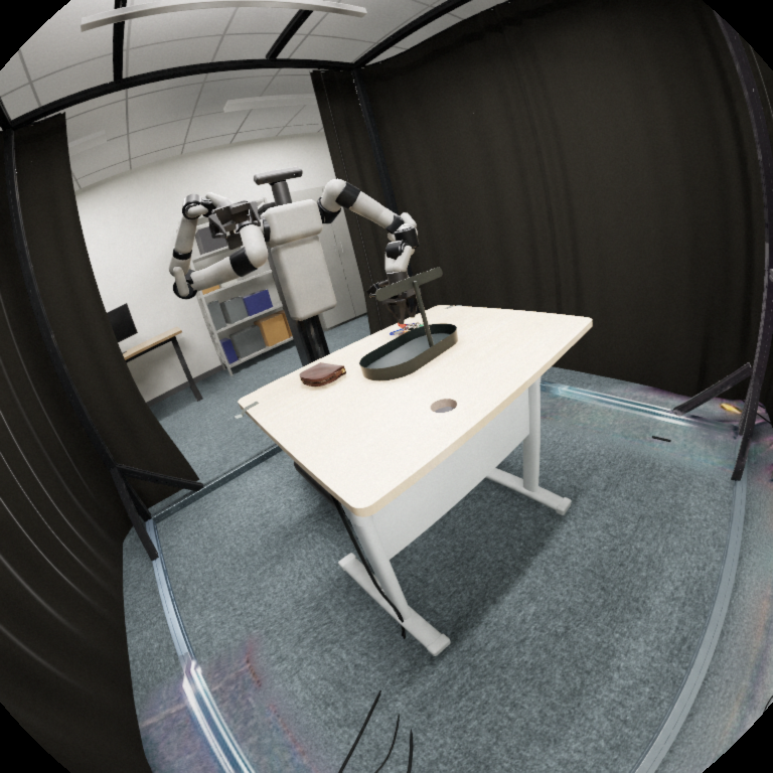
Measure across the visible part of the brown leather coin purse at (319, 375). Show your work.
Physical size ~ 9.9 cm
Edges: (304, 383), (340, 365)
Apparent size = sqrt((340 - 304)**2 + (383 - 365)**2) = 40 px
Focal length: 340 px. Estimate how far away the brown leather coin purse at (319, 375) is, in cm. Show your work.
Distance = focal length * physical size / apparent size = 340 * 9.9 / 40 = 84.2 cm
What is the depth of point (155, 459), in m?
1.639
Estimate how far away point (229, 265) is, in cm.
95.3
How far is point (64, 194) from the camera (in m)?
1.014
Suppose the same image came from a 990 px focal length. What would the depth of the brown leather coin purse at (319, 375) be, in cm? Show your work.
Distance = focal length * physical size / apparent size = 990 * 9.9 / 40 = 245.0 cm
